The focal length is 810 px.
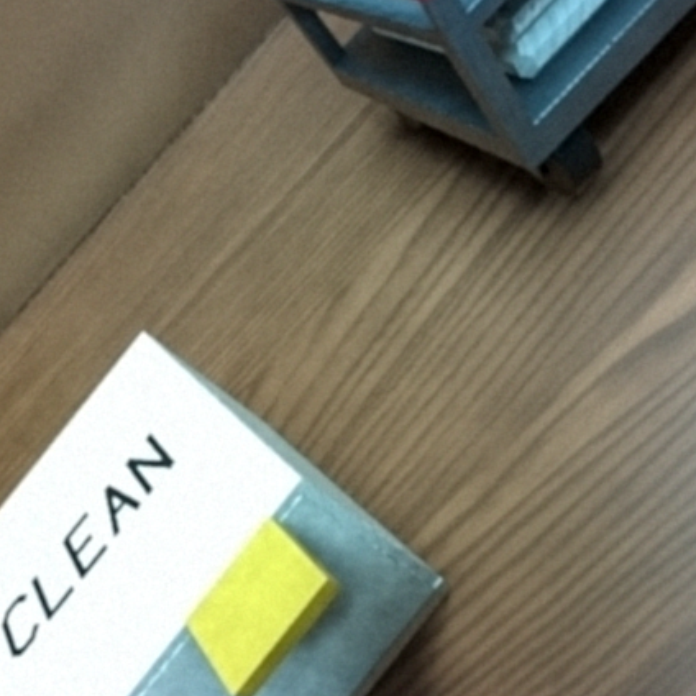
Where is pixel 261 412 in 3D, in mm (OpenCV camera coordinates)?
(-34, 26, 313)

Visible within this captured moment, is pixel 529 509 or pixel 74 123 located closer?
pixel 529 509

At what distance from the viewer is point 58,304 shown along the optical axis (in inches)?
19.63

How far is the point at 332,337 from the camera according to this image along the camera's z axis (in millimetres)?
313

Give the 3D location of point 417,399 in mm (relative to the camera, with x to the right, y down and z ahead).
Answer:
(23, 17, 267)

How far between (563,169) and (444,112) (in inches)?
1.77

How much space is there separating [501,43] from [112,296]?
0.907 ft

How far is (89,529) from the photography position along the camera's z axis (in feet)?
0.707

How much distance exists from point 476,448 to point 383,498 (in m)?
0.034

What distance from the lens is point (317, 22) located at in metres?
0.335

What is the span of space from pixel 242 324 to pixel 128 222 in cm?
18.0

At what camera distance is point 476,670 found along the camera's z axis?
19.9 centimetres

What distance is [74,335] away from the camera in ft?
1.506

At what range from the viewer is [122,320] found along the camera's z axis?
432 mm

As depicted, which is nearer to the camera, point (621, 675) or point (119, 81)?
point (621, 675)

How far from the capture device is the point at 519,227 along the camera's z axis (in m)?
0.285

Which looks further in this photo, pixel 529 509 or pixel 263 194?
pixel 263 194
